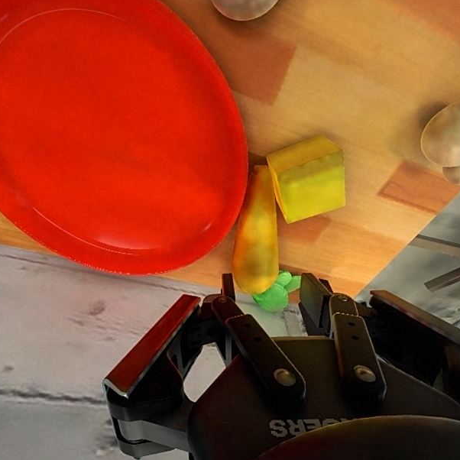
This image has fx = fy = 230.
how much distance between gripper fingers and the yellow toy vegetable at pixel (264, 285)
Answer:
Estimated at 0.029 metres.
How far is the red plate at pixel (42, 68) in front of your fingers, counting only the direction they point?
Answer:
Approx. 0.007 metres.
left/right + up/down from the tool axis to the red plate at pixel (42, 68)
Answer:
0.134 metres left and 0.132 metres up, then it's aligned.
Horizontal and vertical move so the jaws point at pixel (393, 173)?
Answer:
Move 0.100 metres right and 0.076 metres up.
